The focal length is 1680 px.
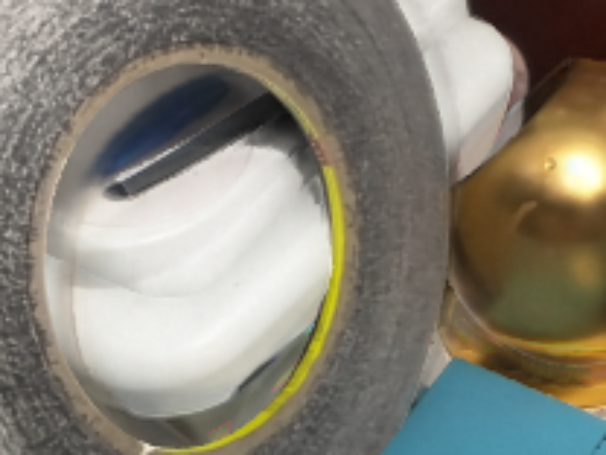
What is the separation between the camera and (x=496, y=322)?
0.388m

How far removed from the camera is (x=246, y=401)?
363mm

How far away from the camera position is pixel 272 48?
0.344m

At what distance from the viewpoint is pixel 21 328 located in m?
0.311

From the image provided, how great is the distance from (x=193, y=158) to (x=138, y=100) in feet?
0.089

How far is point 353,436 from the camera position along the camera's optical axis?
0.372 metres

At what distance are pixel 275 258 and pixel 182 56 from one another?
5.4 cm

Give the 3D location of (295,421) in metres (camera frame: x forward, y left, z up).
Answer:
(0.361, 0.002, -0.042)

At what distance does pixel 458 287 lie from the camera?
393mm

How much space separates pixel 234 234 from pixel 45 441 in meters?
0.066

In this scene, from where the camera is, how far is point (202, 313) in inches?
13.80

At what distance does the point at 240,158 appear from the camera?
0.371 meters

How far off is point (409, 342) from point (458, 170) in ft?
0.161

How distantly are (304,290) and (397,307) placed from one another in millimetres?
28

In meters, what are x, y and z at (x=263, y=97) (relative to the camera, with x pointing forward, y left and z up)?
(0.376, 0.009, 0.029)

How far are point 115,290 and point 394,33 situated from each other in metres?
0.082

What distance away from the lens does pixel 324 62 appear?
35.4 cm

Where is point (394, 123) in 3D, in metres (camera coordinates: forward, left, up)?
(0.370, -0.020, 0.023)
